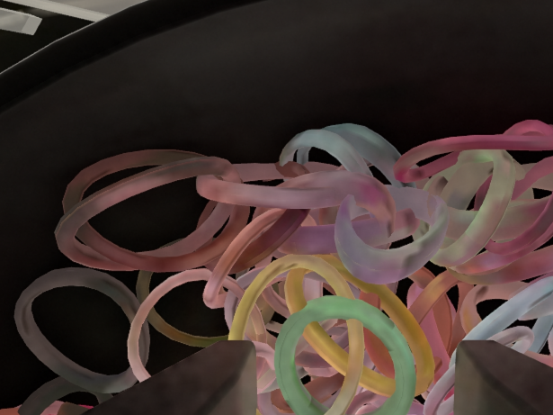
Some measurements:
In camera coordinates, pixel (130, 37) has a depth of 7cm.
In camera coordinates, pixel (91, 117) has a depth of 8cm.
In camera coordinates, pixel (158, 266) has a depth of 10cm.
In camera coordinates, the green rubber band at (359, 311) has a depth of 10cm.
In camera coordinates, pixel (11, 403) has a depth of 12cm.
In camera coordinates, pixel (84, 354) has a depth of 12cm.
